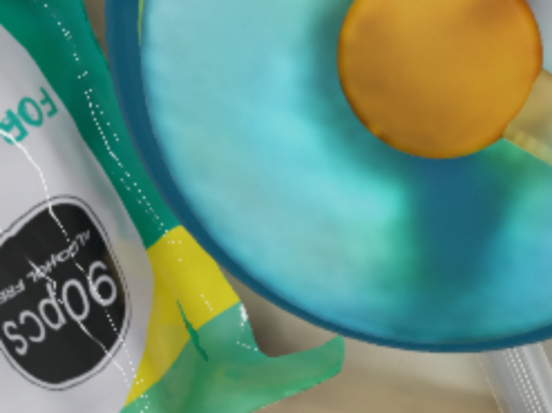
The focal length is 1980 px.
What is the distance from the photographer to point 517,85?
0.21m

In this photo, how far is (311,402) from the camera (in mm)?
449

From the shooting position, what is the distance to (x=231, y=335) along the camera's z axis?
423 mm

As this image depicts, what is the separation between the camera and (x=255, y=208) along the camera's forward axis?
0.737ft

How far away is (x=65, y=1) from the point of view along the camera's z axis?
0.40 meters

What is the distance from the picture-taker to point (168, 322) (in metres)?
0.41

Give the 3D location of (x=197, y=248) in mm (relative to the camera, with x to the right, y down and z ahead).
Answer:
(-16, 9, 417)

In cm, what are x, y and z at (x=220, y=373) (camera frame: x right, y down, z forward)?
(-1.1, 3.5, 41.5)

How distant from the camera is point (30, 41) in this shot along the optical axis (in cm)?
40.1

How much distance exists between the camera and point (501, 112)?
0.709 ft

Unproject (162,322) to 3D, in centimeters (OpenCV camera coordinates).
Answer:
(-2.3, 2.3, 40.7)

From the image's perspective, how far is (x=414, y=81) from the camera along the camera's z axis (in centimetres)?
21.6

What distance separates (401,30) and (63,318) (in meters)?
0.19
